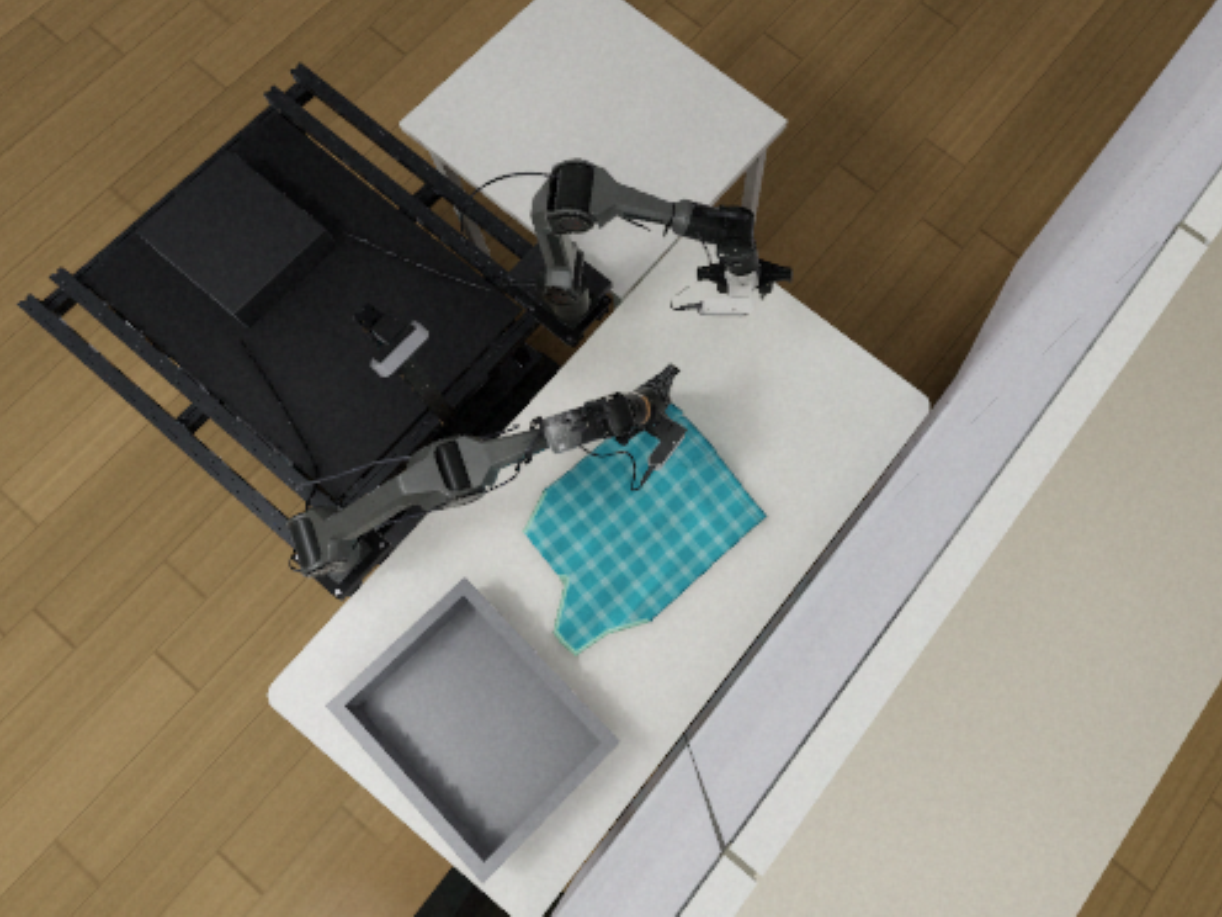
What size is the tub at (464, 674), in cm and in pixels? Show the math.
Real span: about 38.0 cm
Edge pixels: (392, 643), (551, 812)
Span in pixels = sqrt((551 - 392)^2 + (812 - 643)^2) = 232 px
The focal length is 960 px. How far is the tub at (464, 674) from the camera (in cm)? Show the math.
Depth = focal length * real span / span in pixels = 960 * 38.0 / 232 = 157.2 cm
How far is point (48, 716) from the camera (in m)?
2.29
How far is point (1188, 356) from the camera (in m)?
1.68
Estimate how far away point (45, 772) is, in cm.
226.0
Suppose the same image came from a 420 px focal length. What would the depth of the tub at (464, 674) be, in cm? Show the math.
Depth = focal length * real span / span in pixels = 420 * 38.0 / 232 = 68.8 cm
